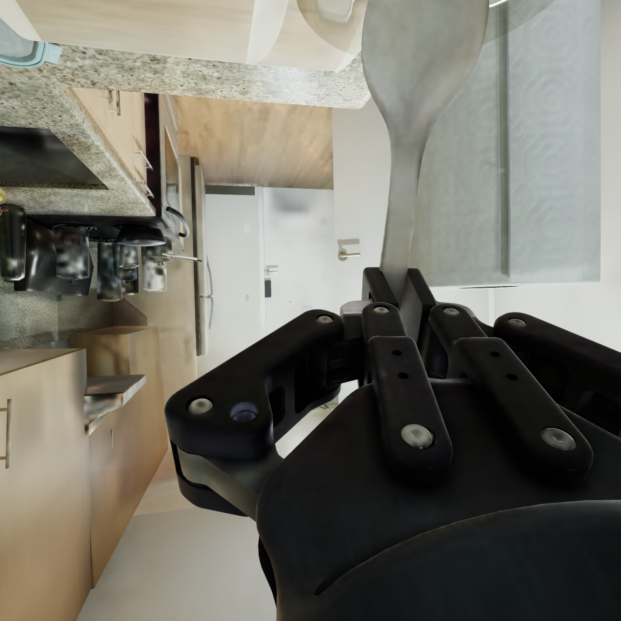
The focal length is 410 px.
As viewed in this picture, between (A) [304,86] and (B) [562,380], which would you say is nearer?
(B) [562,380]

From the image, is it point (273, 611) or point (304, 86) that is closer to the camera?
point (304, 86)

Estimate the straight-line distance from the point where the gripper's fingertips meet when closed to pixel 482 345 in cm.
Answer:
7.3

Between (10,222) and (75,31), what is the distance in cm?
128.2

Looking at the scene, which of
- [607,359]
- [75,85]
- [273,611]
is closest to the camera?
[607,359]

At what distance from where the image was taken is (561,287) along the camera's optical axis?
1787 millimetres

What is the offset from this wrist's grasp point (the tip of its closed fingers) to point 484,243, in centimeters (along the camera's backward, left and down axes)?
(-7.1, -7.1, -3.1)

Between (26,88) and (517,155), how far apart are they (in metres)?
0.867

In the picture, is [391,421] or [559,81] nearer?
[391,421]

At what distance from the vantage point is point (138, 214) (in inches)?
69.77

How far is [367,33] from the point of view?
0.408 feet

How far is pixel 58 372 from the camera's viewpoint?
1456 millimetres

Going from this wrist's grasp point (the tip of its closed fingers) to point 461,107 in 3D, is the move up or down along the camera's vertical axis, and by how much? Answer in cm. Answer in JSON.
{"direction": "up", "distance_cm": 11.5}

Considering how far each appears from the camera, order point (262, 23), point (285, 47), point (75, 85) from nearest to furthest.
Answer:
1. point (262, 23)
2. point (285, 47)
3. point (75, 85)

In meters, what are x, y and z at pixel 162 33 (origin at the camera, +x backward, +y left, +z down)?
(-0.565, 0.205, -0.384)

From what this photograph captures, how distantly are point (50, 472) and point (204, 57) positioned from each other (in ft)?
4.550

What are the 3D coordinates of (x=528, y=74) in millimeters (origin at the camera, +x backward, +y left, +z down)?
(-232, -124, -134)

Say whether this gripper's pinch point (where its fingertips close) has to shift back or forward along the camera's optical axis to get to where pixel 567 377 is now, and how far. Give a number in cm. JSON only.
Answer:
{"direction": "back", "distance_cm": 5.5}

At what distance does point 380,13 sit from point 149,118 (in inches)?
78.51

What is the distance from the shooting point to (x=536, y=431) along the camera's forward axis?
7.6cm

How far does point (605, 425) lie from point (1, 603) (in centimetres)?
149.0

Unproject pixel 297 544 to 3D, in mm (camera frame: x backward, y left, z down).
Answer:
(-64, 2, 36)

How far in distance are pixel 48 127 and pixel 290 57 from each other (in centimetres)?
61.3

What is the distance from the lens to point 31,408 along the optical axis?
1249mm

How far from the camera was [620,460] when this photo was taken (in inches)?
3.08

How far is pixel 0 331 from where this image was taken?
166.0 centimetres

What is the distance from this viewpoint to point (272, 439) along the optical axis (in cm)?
8.8
